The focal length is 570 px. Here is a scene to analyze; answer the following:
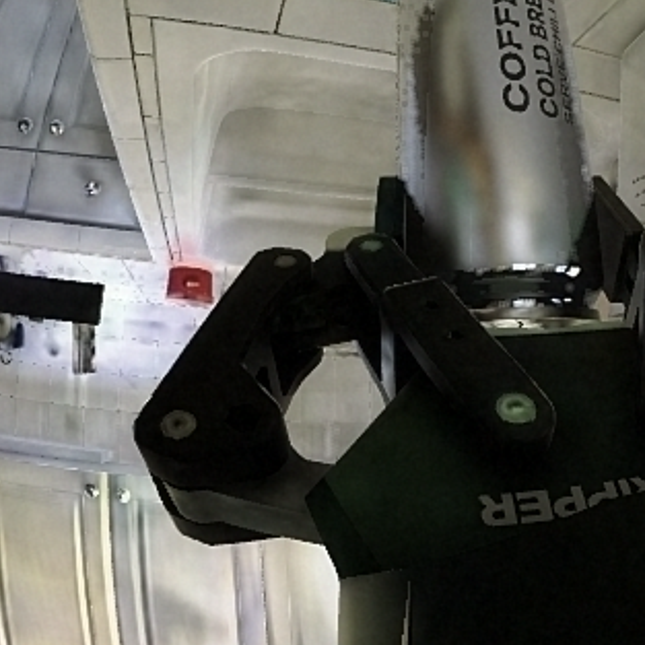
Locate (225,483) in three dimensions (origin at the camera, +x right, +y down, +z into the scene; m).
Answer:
(-0.015, 0.025, 0.086)

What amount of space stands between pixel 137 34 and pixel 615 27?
0.366m

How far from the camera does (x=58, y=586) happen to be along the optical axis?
1.283 meters

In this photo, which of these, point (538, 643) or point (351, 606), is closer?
point (538, 643)

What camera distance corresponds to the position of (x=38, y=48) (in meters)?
1.136

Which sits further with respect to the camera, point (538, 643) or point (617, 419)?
point (617, 419)

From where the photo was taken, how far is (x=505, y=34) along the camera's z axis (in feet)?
0.429

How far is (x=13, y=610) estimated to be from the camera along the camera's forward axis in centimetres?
124.6

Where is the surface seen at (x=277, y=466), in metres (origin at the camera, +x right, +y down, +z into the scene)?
(-0.007, 0.022, 0.087)

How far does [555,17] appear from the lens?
0.448 feet

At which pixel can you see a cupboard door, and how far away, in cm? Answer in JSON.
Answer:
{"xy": [42, 571], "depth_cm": 128.0}

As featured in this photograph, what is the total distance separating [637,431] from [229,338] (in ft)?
0.226

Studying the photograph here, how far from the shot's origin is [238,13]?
1.166ft

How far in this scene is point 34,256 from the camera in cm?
119.2

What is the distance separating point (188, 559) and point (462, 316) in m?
1.457

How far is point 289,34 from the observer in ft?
1.242
